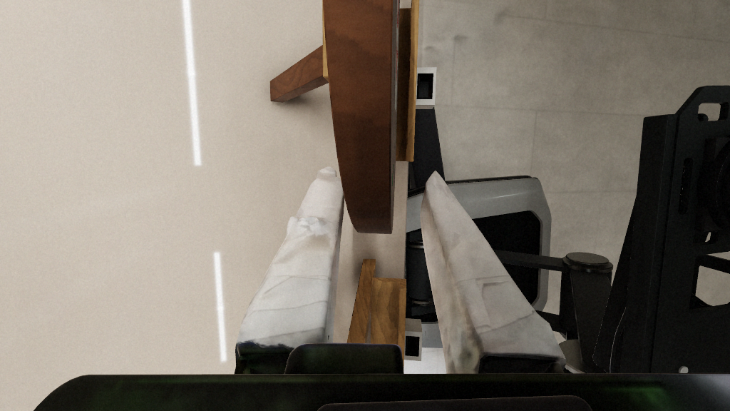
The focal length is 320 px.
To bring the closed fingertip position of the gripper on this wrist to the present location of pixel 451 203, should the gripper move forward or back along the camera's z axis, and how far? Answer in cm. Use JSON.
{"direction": "back", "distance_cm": 2.5}

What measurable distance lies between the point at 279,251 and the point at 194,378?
0.132 feet

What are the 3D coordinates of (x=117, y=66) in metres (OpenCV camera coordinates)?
(-0.138, -0.078, 0.177)

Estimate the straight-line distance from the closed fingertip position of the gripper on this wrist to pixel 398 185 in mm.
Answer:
92

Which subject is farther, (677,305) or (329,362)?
(677,305)

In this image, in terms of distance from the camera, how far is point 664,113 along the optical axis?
4.464 feet

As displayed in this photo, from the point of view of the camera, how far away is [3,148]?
0.171 meters

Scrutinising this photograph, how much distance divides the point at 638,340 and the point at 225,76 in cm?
41.7

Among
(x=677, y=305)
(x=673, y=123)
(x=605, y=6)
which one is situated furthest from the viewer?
(x=605, y=6)

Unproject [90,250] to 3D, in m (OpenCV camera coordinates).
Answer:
(-0.163, 0.027, 0.188)

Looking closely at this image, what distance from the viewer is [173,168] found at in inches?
7.52

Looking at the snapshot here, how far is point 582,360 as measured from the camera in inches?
16.82

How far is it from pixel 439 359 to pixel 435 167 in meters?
0.801

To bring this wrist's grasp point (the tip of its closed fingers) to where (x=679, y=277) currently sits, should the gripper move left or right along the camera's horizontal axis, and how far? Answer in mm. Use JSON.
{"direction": "right", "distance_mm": 281}

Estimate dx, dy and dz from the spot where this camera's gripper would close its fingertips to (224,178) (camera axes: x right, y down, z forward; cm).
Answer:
(-9.4, -0.5, 6.4)

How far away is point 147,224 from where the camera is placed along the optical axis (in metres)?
0.193

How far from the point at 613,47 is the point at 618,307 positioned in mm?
1358

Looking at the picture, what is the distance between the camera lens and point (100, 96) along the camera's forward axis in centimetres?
17.7

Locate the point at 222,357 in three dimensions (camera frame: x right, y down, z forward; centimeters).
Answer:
(-9.7, 10.4, 21.6)

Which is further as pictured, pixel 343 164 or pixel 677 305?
pixel 677 305

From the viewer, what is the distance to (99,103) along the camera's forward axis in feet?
0.583

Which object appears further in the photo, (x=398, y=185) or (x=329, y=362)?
(x=398, y=185)

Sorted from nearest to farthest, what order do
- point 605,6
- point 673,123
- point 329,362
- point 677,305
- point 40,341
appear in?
point 329,362
point 40,341
point 673,123
point 677,305
point 605,6

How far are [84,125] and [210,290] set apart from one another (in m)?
0.119

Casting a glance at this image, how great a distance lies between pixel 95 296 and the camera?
19.3 cm

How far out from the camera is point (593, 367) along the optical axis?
1.349 ft

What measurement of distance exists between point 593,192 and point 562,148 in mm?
255
